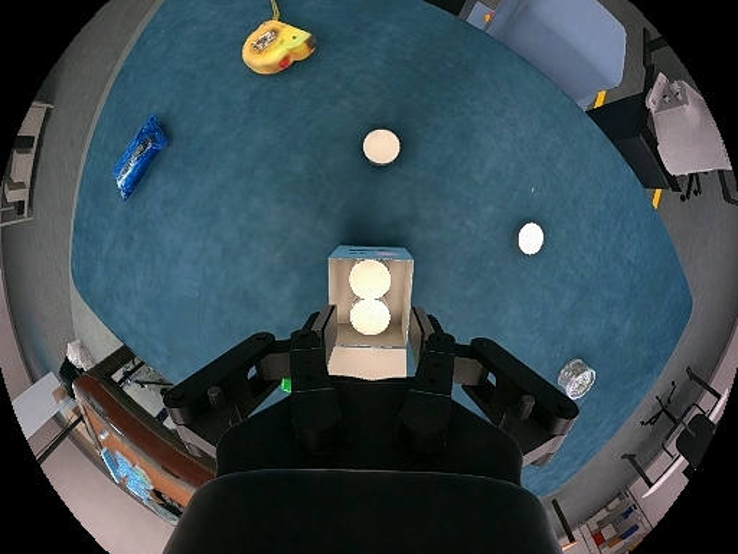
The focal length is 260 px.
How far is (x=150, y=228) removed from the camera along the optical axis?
28.6 cm

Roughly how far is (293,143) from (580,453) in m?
0.892

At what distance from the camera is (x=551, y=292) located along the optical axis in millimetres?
296

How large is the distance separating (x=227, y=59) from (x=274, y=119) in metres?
0.133

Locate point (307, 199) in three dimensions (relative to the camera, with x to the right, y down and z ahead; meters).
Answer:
(-0.068, -0.085, 0.275)

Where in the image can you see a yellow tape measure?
(274, 58)

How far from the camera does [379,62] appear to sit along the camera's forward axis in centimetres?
23.0

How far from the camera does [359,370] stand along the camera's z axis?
0.227m

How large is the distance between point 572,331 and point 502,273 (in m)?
0.176

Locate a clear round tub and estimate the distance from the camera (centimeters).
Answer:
[572, 370], 30.9 centimeters

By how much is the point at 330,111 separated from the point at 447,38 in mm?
179

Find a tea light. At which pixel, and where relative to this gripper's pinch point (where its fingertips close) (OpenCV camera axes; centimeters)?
(523, 243), offset (17.8, -6.7, 11.4)

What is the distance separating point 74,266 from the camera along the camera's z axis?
0.307m

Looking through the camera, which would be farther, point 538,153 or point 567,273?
point 567,273

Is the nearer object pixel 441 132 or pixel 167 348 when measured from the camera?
pixel 441 132

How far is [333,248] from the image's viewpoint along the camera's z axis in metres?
0.289

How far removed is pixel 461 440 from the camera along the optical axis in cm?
5.6

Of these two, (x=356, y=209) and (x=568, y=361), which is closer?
(x=356, y=209)

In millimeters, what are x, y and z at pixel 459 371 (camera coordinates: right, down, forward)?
(39, 41, 105)

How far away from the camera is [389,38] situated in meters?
0.219

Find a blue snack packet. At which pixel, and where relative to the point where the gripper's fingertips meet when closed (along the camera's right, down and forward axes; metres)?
(153, 136), offset (-0.291, -0.216, 0.077)
